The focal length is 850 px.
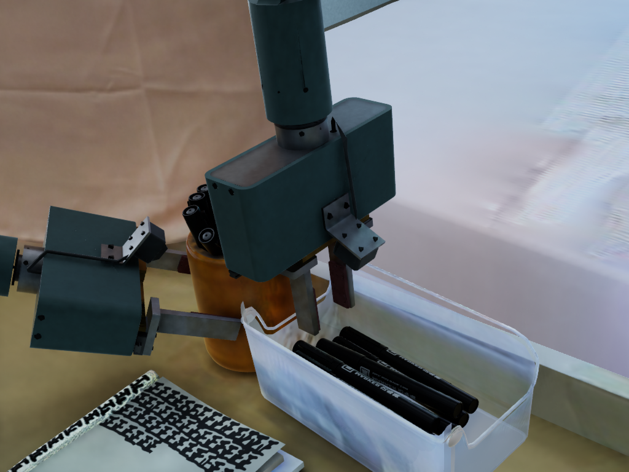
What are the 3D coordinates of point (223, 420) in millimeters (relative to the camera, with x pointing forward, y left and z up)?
(637, 68, -138)

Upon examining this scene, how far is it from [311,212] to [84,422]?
24.5 centimetres

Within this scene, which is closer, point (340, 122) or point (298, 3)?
point (298, 3)

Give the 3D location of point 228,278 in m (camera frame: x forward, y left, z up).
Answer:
(0.658, 0.067, -0.033)

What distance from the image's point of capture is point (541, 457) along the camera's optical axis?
592mm

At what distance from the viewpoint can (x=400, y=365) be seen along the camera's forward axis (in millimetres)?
672

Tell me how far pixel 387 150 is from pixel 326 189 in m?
0.069

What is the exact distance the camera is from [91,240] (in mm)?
688

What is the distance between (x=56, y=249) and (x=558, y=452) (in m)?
0.403

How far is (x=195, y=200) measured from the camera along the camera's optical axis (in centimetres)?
67.2

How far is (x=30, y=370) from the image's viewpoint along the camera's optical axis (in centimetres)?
74.9

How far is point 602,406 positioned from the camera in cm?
57.8

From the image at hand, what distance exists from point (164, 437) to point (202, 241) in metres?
0.149

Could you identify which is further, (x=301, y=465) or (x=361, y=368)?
(x=361, y=368)

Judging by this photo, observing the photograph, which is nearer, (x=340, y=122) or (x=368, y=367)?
(x=340, y=122)

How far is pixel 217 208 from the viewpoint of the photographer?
1.866 feet

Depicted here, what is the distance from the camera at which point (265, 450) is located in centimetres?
60.1

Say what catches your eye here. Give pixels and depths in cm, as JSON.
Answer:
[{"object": "black marker", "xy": [406, 387], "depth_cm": 63.5}]
